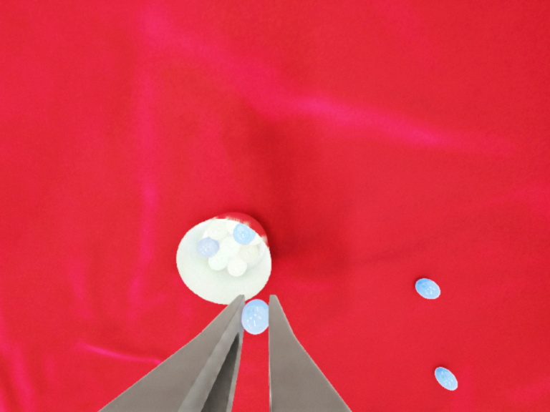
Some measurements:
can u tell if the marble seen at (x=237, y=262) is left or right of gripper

left

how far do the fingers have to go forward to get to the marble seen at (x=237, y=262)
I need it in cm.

3.0cm

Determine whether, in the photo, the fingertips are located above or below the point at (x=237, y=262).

below

